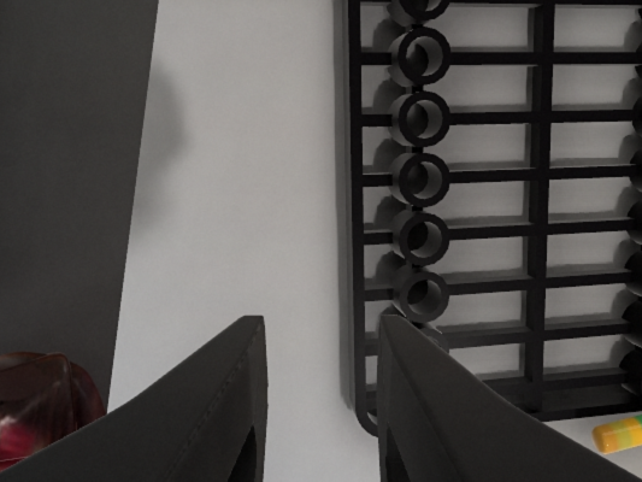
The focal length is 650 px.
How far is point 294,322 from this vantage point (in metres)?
0.17

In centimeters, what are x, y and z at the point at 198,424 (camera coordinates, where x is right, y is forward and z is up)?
(-0.9, 4.8, -1.4)

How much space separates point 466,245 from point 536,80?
47 millimetres

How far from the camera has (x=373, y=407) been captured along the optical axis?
0.567 ft

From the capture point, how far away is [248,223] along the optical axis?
0.540 feet

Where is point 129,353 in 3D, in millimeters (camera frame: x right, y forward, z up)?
(-49, 165, -29)

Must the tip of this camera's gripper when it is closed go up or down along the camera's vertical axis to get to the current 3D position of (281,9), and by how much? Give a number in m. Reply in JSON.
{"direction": "up", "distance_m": 0.072}

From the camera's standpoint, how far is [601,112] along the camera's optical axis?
0.560 feet

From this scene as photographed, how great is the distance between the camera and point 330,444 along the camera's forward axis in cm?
17.8

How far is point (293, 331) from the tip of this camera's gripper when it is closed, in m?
0.08

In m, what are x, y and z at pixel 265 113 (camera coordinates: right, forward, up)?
(-0.014, 0.161, 0.032)

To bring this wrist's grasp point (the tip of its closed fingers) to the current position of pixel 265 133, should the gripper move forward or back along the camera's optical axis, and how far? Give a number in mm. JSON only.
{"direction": "forward", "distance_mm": 74}

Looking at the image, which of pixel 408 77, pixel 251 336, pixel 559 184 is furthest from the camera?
pixel 559 184

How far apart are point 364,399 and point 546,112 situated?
3.49 inches

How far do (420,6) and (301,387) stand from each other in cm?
10.4

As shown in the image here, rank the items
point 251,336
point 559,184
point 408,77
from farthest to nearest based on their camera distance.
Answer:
point 559,184, point 408,77, point 251,336

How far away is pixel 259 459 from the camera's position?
7.9cm

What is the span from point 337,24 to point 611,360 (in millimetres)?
124

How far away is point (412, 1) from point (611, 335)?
0.11 metres

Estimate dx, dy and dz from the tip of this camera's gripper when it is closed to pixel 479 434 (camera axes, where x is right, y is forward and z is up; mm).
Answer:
(11, -43, 2)

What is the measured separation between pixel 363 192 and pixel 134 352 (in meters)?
0.07

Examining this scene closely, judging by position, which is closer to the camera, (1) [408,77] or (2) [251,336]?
(2) [251,336]

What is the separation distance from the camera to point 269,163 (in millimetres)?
163

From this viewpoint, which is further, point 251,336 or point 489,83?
point 489,83

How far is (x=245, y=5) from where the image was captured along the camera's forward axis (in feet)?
0.51

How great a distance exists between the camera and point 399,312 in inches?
6.91
